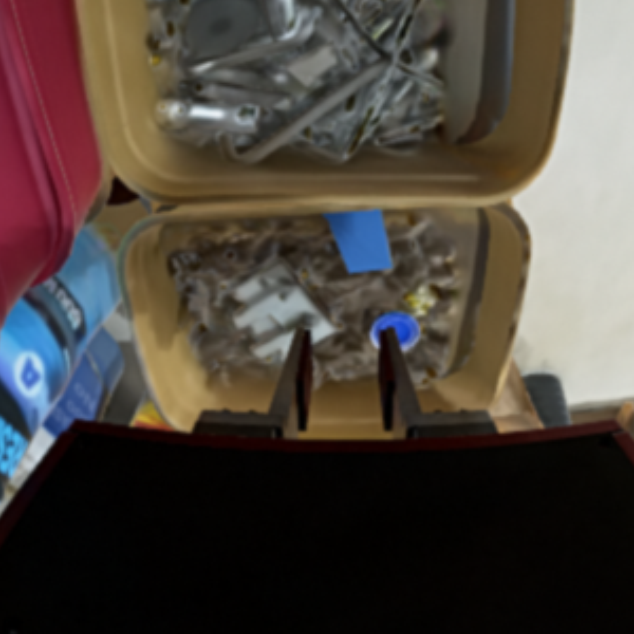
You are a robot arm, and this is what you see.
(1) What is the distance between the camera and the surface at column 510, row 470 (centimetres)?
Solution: 11.0 centimetres
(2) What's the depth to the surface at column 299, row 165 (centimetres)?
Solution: 21.6 centimetres
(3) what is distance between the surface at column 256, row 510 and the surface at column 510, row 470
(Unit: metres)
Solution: 0.061 metres
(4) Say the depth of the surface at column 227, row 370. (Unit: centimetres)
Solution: 33.8 centimetres
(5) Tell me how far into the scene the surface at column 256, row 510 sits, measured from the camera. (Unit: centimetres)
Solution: 10.4 centimetres
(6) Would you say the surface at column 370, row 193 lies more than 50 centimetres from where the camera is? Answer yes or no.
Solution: no
